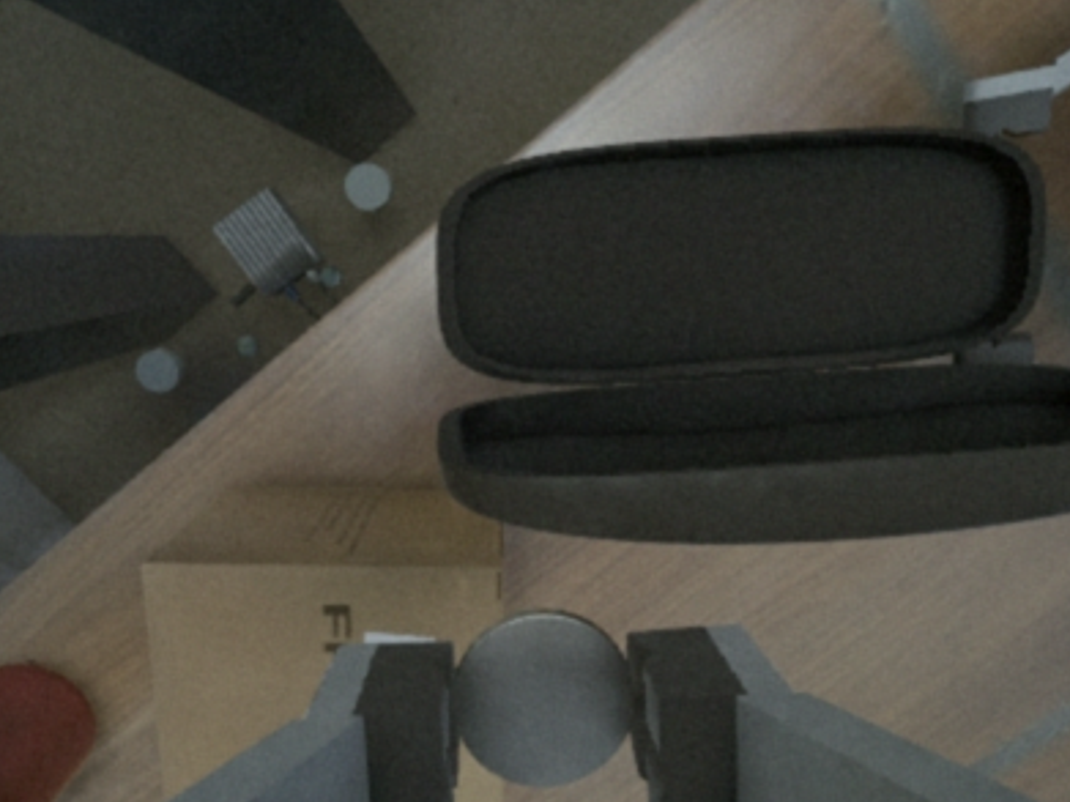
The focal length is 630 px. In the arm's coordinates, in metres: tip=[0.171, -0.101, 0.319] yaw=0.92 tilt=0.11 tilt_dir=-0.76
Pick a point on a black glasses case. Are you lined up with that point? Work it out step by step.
Black glasses case: pixel (721, 275)
Going straight down, the gripper lands at: (513, 351)
Error right in the image ~ 0.059 m
Error up in the image ~ 0.046 m
Image right, in the arm's axes = (cos(yaw), sin(yaw)) = (cos(0.92), sin(0.92)) = (0.606, 0.796)
Image up, in the arm's axes = (-sin(yaw), cos(yaw)) = (-0.796, 0.606)
Move = error right * image right + error up * image up = 0.059 * (0.606, 0.796) + 0.046 * (-0.796, 0.606) = (-0.001, 0.075) m
Goal = tip + move = (0.171, -0.101) + (-0.001, 0.075) = (0.170, -0.026) m
Length of the move = sqrt((-0.001)**2 + 0.075**2) = 0.075 m
Lined up (within 0.02 m)? 0.075 >= 0.02, so no
